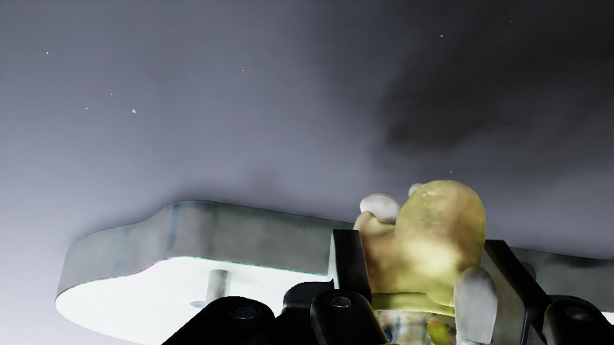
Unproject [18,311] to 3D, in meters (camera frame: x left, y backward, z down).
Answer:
(0.177, -0.386, 0.086)

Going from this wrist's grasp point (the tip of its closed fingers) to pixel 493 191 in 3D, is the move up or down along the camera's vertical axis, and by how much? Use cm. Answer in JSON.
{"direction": "up", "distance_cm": 2.0}

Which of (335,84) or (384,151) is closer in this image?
(335,84)

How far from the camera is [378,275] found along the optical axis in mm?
155

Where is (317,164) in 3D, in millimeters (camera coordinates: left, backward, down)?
(-3, -193, -2)

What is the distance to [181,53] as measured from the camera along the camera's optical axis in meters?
0.147

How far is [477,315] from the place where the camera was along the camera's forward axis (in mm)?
140

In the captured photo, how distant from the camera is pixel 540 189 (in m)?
0.200

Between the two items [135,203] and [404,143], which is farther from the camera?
[135,203]

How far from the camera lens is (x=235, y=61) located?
0.148 m

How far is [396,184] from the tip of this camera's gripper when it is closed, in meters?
0.036

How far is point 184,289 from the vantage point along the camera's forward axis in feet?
0.802

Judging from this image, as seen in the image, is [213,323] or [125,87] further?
[125,87]

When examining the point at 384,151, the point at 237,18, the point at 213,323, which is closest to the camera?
the point at 213,323

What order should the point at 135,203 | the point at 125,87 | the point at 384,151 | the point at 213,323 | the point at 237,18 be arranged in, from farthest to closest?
1. the point at 135,203
2. the point at 384,151
3. the point at 125,87
4. the point at 237,18
5. the point at 213,323

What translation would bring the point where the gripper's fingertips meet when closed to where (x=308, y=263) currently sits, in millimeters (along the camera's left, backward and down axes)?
(29, -47, 6)

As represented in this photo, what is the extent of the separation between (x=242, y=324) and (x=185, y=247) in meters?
0.102

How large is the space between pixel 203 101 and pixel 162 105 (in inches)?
0.46

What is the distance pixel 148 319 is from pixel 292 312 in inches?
7.12

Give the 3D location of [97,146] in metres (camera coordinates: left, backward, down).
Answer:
(0.063, -0.190, -0.008)

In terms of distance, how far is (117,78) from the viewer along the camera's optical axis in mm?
157

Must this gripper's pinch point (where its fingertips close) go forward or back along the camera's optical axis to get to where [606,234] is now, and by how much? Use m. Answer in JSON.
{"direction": "forward", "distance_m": 0.056}

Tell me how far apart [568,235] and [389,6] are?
141 mm

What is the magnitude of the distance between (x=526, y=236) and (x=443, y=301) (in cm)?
10.3

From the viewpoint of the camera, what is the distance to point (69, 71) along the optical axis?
0.156 m

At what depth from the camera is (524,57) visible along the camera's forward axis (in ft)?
0.463

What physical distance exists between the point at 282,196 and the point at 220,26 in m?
0.088
